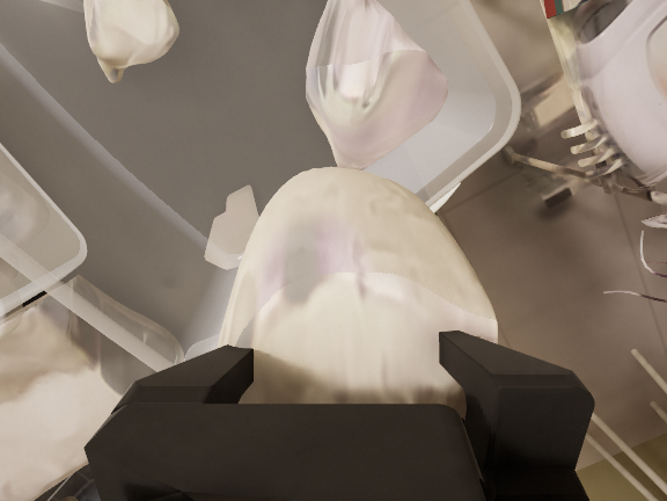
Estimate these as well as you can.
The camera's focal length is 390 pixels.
front-most of the spot at pixel (350, 85), the spot at pixel (319, 249) - The spot at pixel (319, 249).
front-most of the spot at pixel (555, 437), the spot at pixel (609, 145) - The spot at pixel (555, 437).
front-most of the spot at pixel (484, 411), the spot at pixel (307, 202) - The spot at pixel (484, 411).
estimated depth of the spot at pixel (435, 232) - 0.139 m.
range the spot at pixel (319, 249) to the spot at pixel (555, 437) - 0.076 m.
